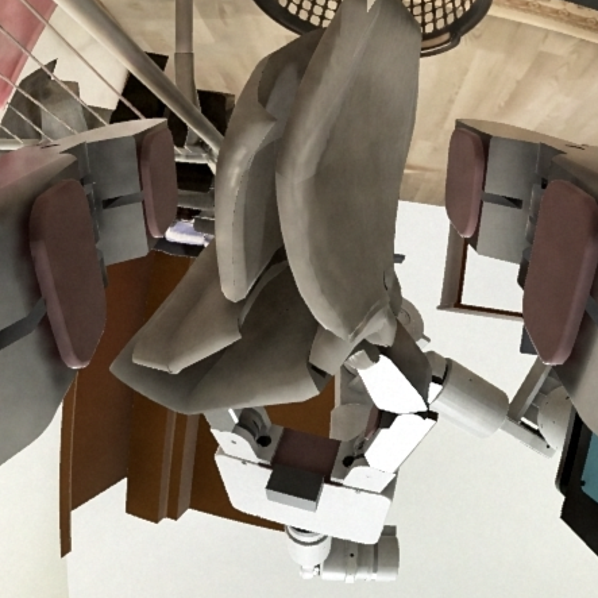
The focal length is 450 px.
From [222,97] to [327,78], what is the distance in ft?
1.421

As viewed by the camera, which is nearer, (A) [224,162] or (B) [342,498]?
(A) [224,162]

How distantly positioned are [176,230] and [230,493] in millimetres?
475

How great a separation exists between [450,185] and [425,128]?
1.962m

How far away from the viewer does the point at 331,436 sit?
641mm

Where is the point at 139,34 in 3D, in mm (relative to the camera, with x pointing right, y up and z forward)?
(-593, 958, 1368)

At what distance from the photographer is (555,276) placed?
6.6cm

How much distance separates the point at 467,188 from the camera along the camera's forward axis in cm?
11.4

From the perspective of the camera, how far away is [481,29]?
1074mm

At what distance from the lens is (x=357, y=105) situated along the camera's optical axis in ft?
0.551

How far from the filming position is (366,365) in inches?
9.02

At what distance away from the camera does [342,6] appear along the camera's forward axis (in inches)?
4.66

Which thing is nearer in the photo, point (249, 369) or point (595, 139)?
point (249, 369)

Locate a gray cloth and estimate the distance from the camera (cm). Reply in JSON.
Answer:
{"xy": [294, 232], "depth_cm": 15.1}

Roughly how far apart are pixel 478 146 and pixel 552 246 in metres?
0.051

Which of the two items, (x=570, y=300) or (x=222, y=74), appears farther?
(x=222, y=74)

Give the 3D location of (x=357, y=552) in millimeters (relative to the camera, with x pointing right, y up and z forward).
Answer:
(72, -328, 512)

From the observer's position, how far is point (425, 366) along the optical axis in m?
0.261
